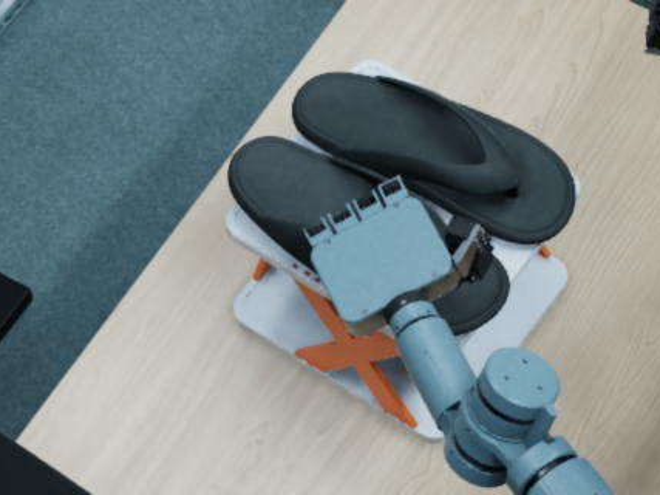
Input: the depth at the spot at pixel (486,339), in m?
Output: 2.41 m
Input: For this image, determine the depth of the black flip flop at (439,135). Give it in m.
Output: 2.33 m
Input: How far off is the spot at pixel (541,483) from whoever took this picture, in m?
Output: 1.90 m
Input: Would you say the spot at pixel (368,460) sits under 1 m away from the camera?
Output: nope
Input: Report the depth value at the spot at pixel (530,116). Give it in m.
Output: 2.57 m
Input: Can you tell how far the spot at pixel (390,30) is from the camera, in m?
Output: 2.63 m
